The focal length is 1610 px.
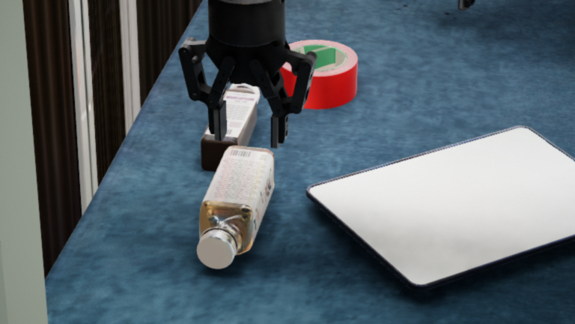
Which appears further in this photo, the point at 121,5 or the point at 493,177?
the point at 121,5

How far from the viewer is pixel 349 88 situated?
2000 mm

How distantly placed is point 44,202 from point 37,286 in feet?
4.753

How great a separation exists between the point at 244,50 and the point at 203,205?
0.200m

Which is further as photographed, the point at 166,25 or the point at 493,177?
the point at 166,25

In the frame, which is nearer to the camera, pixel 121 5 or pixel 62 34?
pixel 62 34

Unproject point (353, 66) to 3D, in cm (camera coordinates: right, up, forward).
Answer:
(8.1, 11.8, 199.4)

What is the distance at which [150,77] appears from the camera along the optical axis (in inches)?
105.30

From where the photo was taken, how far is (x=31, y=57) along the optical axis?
195.1 centimetres

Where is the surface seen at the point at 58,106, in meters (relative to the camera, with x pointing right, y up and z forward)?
(-0.290, 0.070, 2.037)

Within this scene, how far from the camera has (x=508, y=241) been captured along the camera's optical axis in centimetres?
169.7

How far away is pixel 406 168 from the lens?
1.827 m

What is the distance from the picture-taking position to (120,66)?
2.547m

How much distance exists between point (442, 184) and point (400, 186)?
0.047m

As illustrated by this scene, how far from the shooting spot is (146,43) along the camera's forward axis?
2634 mm

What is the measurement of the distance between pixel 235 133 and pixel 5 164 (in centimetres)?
125.9

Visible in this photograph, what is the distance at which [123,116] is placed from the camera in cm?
262.1
